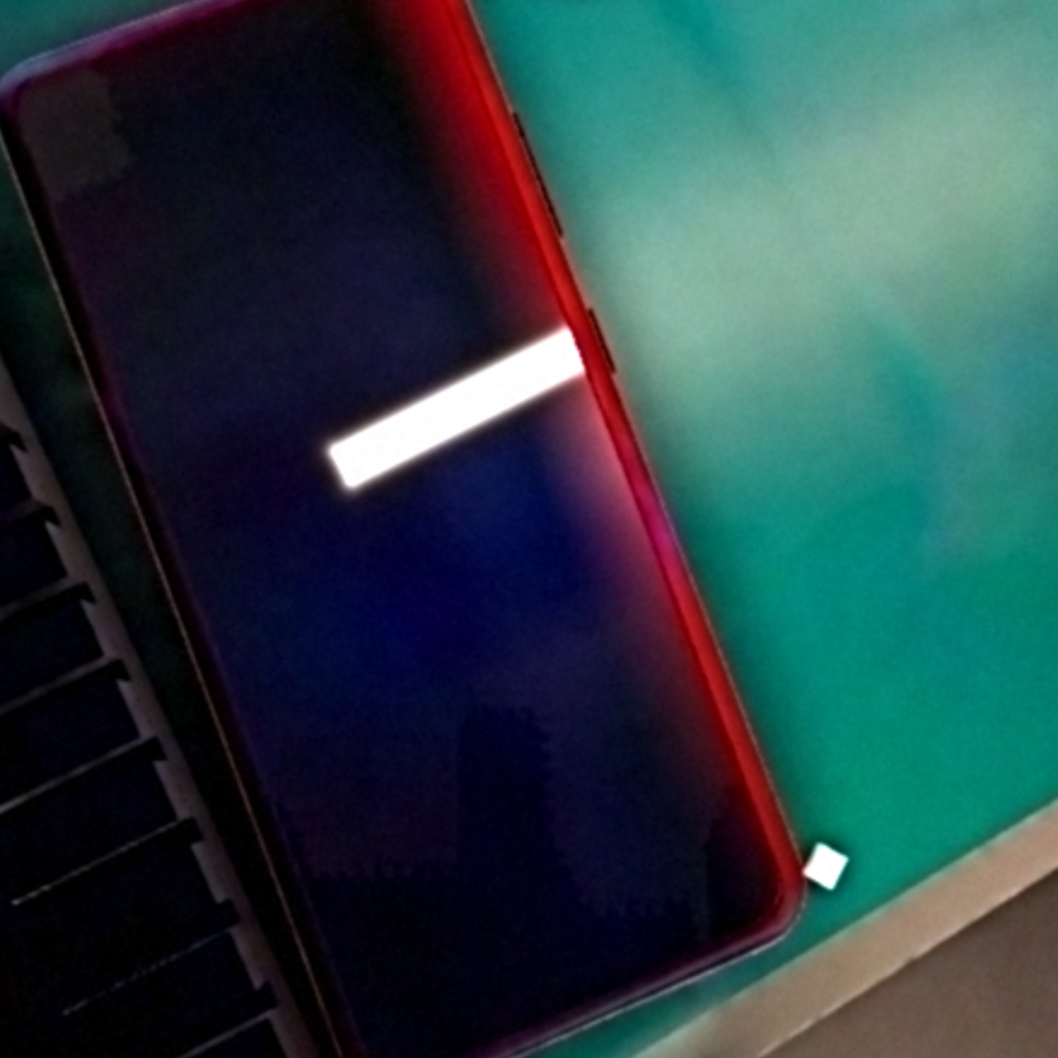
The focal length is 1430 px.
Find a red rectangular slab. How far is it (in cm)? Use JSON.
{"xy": [264, 237], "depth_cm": 22.6}
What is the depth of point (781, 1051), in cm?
79.2
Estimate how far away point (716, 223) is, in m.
0.24
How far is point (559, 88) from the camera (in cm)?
24.5
